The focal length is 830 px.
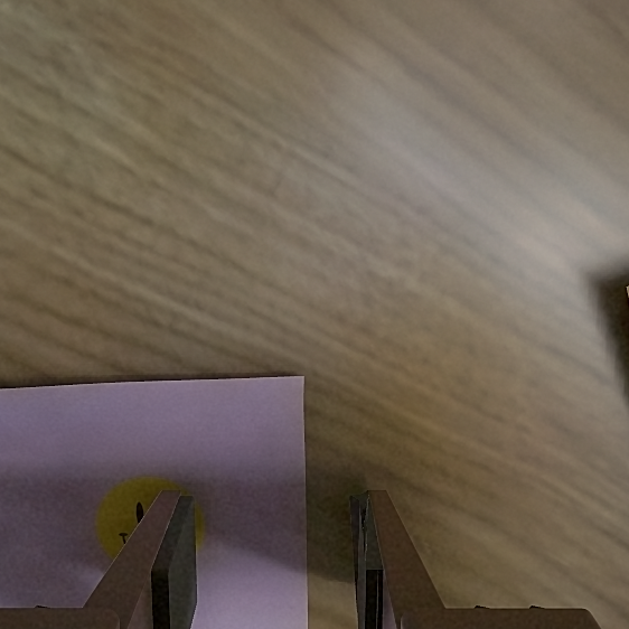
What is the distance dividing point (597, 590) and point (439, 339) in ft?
0.232

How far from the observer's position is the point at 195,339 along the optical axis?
177mm

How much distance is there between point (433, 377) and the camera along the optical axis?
180mm

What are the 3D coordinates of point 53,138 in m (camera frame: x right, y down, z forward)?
(-0.053, -0.036, 0.170)

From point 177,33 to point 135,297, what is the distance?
54 mm

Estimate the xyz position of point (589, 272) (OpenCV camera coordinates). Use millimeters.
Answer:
(58, -9, 177)

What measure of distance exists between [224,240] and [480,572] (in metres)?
0.095

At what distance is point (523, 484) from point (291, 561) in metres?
0.055

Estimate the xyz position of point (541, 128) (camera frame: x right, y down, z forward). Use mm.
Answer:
(46, -38, 172)

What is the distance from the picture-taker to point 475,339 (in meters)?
0.179

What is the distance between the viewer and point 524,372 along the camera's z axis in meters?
0.180

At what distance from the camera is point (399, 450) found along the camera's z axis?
0.182 metres

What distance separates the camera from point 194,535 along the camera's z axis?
174 millimetres

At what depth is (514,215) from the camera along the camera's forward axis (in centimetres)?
17.4

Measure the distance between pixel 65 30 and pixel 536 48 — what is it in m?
0.094

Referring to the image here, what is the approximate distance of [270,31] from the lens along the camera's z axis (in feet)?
0.549

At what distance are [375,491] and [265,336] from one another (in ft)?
0.134

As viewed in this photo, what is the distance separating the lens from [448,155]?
172 millimetres
